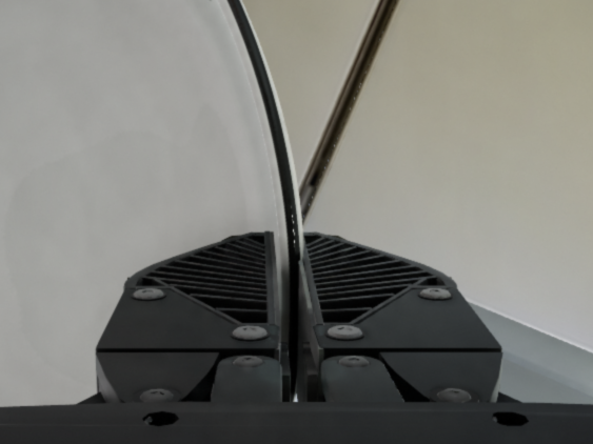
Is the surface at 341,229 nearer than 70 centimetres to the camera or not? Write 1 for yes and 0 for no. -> 0
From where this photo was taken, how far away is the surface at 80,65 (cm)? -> 23.6 centimetres
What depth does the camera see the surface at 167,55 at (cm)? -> 21.6 centimetres
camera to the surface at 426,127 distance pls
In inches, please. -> 49.8 inches
